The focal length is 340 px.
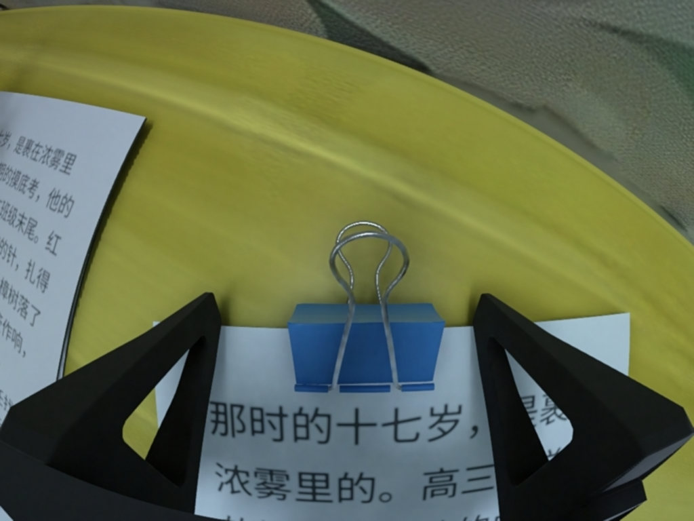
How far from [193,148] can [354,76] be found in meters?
0.079

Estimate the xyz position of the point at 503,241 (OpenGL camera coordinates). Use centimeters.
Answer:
(6.3, 0.8, -12.8)

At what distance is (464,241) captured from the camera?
12.8cm

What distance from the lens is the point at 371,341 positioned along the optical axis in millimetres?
107

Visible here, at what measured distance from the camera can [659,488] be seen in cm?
10.6

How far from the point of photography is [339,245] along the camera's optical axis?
0.288 feet

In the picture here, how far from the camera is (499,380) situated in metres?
0.096

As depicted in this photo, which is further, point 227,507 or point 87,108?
point 87,108

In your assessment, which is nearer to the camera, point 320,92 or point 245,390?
point 245,390

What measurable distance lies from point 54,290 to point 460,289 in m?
0.182

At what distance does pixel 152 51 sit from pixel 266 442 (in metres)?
0.204

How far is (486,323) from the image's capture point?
0.103 meters

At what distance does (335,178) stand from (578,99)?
4.58 inches

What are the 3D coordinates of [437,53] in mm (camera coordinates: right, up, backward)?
(42, 96, -137)

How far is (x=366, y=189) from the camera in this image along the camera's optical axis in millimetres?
132

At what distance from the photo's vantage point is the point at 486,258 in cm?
12.7

